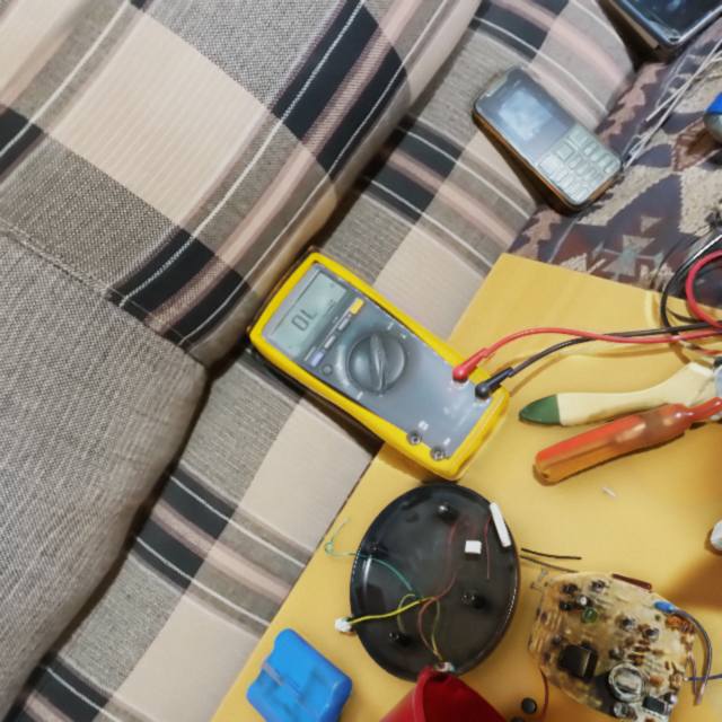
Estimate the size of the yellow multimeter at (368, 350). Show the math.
Physical span ~ 18.4 cm
Edge pixels: (279, 291), (494, 433)
Span in the image = sqrt((494 - 279)**2 + (433 - 291)**2) = 258 px
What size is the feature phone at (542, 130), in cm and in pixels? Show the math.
Physical span ~ 12.1 cm
Edge pixels: (492, 81), (603, 190)
Span in the image = sqrt((603 - 492)**2 + (190 - 81)**2) = 156 px
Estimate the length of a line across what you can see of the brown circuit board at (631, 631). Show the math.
Physical span ~ 6.7 cm
Edge pixels: (600, 711), (651, 584)
Span in the image = sqrt((651 - 600)**2 + (711 - 584)**2) = 137 px
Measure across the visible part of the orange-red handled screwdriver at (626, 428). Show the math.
Physical span ~ 1.8 cm
Edge pixels: (622, 417), (634, 448)
Span in the image = sqrt((634 - 622)**2 + (448 - 417)**2) = 33 px
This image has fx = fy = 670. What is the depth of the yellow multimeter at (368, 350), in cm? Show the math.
Depth = focal length * physical span / span in the image = 670 * 18.4 / 258 = 47.8 cm
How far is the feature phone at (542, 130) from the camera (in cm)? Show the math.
Depth = focal length * physical span / span in the image = 670 * 12.1 / 156 = 52.0 cm
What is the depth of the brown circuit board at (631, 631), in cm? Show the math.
Depth = focal length * physical span / span in the image = 670 * 6.7 / 137 = 32.8 cm
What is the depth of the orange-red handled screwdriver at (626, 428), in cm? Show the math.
Depth = focal length * physical span / span in the image = 670 * 1.8 / 33 = 36.5 cm
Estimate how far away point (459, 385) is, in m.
0.437
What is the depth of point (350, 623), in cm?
42.6
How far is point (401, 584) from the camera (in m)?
0.436
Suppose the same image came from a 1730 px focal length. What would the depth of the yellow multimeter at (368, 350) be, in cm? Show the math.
Depth = focal length * physical span / span in the image = 1730 * 18.4 / 258 = 123.4 cm
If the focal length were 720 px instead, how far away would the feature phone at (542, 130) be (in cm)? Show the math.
Depth = focal length * physical span / span in the image = 720 * 12.1 / 156 = 55.8 cm
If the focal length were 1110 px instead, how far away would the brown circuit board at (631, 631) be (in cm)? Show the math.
Depth = focal length * physical span / span in the image = 1110 * 6.7 / 137 = 54.3 cm
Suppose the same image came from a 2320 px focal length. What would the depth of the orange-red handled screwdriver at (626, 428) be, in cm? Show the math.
Depth = focal length * physical span / span in the image = 2320 * 1.8 / 33 = 126.5 cm
